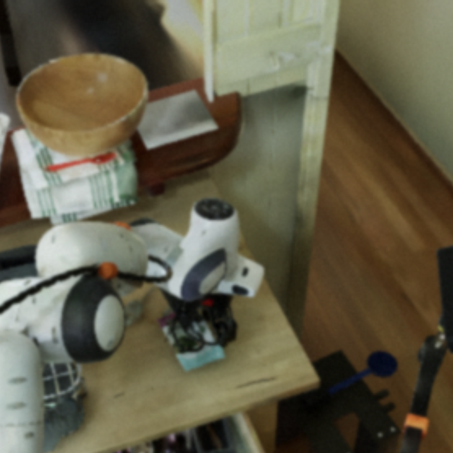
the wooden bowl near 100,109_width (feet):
0.9
